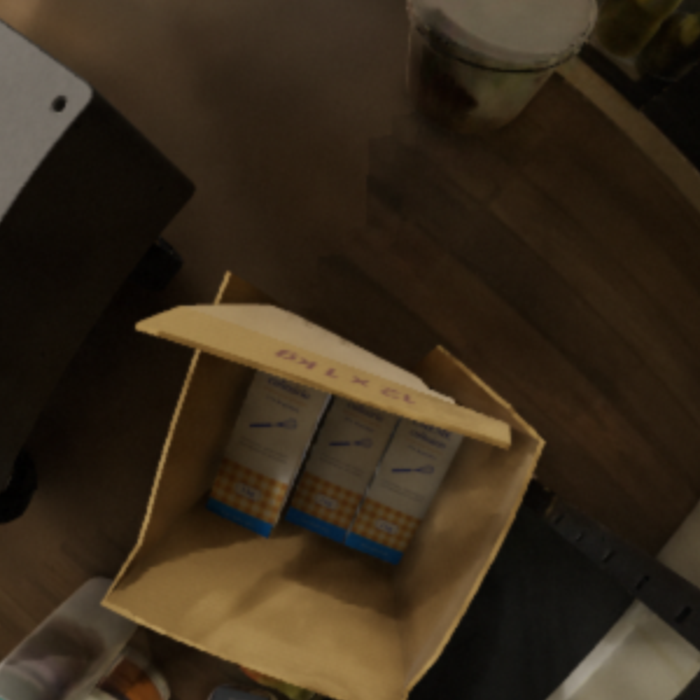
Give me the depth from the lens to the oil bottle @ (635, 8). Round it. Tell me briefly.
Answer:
Maybe 0.46 meters.
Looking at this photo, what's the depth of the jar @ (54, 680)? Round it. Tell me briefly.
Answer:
It's 0.40 meters away.
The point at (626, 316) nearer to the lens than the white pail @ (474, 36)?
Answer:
no
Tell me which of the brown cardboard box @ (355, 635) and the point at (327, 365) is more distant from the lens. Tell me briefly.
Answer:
The brown cardboard box @ (355, 635), I'd say.
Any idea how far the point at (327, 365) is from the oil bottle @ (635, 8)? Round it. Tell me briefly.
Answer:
0.61 meters or so.
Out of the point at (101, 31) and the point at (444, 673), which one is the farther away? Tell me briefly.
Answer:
The point at (101, 31), it's more distant.
